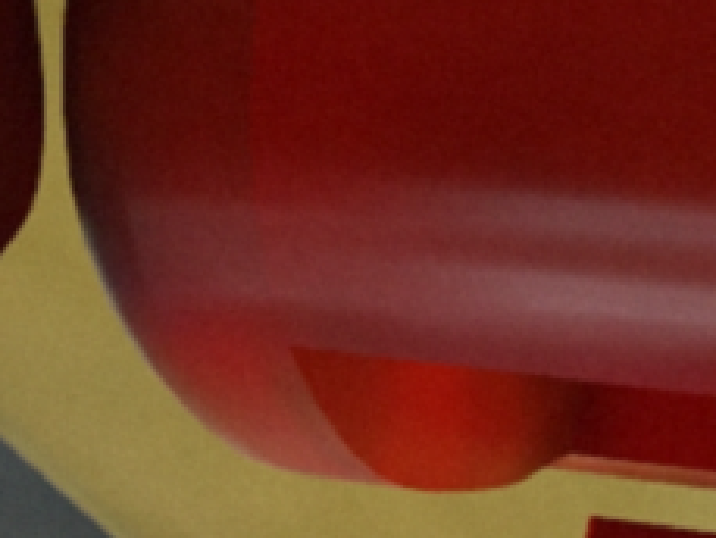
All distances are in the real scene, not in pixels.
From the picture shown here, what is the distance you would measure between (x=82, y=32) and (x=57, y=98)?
0.139 metres

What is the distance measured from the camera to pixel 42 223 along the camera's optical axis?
0.300 m

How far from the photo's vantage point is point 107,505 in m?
0.425

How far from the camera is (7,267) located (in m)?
0.319

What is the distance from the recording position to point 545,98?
11.5 cm

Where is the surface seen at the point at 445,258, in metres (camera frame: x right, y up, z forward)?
(0.005, 0.001, 0.121)

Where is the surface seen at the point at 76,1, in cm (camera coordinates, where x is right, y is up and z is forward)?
(-1.7, 1.7, 12.6)

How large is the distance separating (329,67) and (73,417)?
0.266 metres

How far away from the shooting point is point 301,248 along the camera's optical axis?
0.125 m

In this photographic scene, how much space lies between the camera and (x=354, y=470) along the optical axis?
15.1 cm

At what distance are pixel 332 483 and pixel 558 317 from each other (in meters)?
0.259

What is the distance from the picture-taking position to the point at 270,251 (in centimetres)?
12.6

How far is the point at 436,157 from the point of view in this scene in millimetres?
118

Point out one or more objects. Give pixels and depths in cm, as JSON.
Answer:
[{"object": "red tape dispenser", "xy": [376, 51], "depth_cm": 11.9}]
